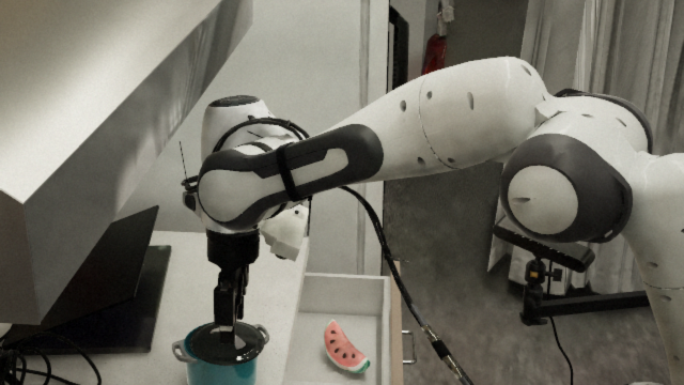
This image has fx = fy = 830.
Check whether the width of the watermelon slice toy is under 0.095 ft. (Y/N) N.
Sanity check: how long is the watermelon slice toy really? [feet] Just the number. 0.4
